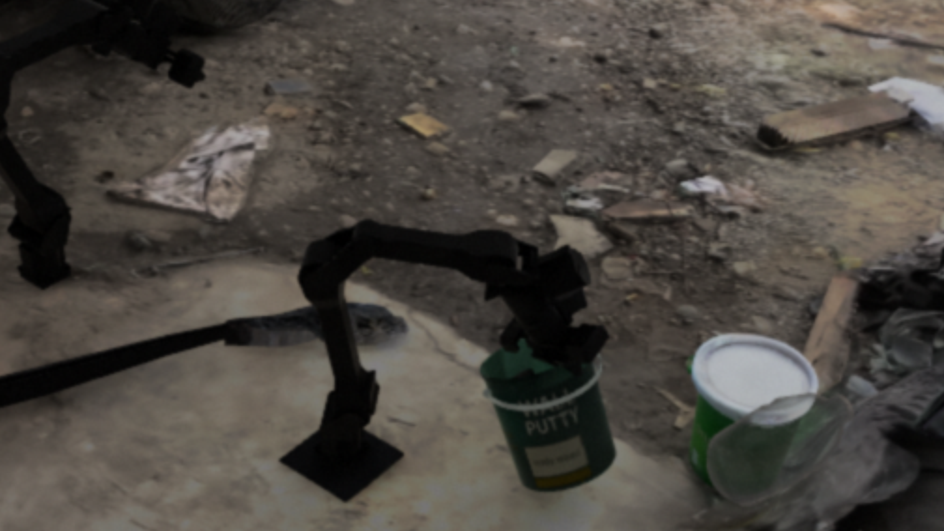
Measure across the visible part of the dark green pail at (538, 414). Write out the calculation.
Real span ≈ 16.6 cm
Opposite edges: (499, 421), (603, 404)
Apparent span = √((603 - 499)² + (421 - 404)²) = 105 px
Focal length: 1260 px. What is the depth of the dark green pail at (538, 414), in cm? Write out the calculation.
Distance = focal length × real span / apparent span = 1260 × 16.6 / 105 = 199.2 cm
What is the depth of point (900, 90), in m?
3.550
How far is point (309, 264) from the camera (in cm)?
176.6
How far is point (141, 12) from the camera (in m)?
2.156
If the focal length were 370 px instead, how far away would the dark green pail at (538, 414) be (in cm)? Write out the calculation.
Distance = focal length × real span / apparent span = 370 × 16.6 / 105 = 58.5 cm
